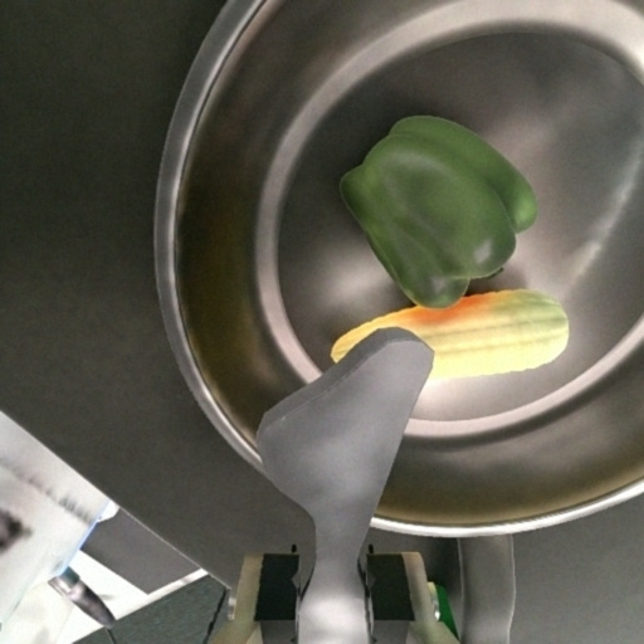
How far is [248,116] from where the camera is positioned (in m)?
0.12

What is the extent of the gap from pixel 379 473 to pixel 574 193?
137 millimetres

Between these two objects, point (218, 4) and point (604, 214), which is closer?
point (218, 4)

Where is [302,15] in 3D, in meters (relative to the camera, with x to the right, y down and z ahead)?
(-0.005, -0.086, 0.107)

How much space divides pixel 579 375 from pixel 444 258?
0.408 feet

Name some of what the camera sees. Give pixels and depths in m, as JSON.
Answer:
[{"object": "dark green capsicum", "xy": [433, 232], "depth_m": 0.111}, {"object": "grey cutlery", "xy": [385, 372], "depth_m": 0.071}]

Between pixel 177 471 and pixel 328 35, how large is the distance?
8.42 inches

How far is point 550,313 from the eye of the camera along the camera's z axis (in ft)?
0.46

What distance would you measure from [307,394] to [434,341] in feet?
0.27

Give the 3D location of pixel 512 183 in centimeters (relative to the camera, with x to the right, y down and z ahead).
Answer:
(5.7, -4.1, 11.2)

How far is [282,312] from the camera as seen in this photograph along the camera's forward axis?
169 millimetres

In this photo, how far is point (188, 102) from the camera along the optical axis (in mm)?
100

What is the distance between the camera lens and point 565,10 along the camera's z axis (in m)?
0.12

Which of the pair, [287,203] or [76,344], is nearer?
[287,203]

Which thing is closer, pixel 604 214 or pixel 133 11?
pixel 133 11

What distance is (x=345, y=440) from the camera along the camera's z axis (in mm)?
79

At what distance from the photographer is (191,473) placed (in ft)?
0.70

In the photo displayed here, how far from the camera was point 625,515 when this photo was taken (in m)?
0.24
